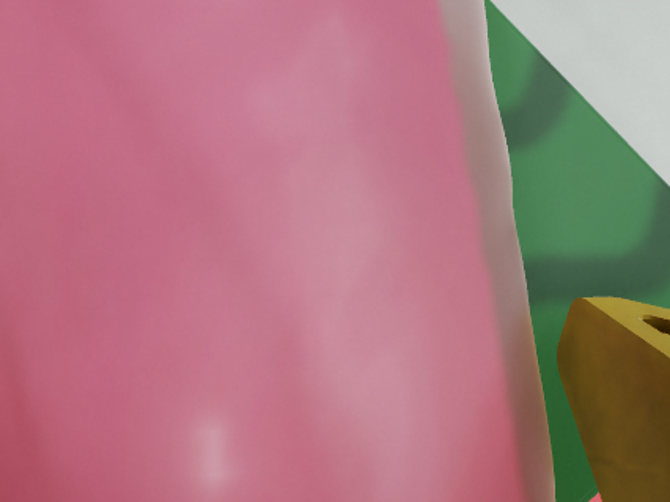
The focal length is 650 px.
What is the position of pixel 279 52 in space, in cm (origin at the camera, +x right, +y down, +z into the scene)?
(-0.7, -2.4, 7.6)

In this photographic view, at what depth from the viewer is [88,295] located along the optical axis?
0.071 metres

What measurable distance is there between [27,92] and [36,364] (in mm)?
33

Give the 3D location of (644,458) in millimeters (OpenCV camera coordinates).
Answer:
(37, 25, 85)

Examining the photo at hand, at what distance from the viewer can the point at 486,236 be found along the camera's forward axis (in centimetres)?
8.1

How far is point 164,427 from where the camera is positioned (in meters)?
0.066

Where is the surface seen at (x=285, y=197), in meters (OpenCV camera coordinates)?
(-0.005, -0.006, 0.071)

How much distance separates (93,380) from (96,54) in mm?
38

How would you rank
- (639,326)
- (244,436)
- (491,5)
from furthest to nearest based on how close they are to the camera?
(491,5)
(639,326)
(244,436)

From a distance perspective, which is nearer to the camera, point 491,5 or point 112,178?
point 112,178

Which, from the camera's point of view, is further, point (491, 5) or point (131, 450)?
point (491, 5)

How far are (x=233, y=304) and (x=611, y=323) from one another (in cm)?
5.1

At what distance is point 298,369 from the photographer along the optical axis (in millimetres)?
66

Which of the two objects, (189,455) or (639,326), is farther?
(639,326)

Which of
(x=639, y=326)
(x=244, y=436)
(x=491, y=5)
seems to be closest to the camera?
(x=244, y=436)

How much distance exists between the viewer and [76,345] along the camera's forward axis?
0.070m

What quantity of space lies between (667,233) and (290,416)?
9.4 centimetres

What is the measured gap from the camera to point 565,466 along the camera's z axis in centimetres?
11.8

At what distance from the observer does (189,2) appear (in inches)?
3.02

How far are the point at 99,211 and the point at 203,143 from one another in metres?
0.014

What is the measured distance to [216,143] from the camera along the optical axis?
0.239 ft

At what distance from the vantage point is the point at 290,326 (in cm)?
6.8

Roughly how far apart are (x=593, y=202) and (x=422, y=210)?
66 millimetres
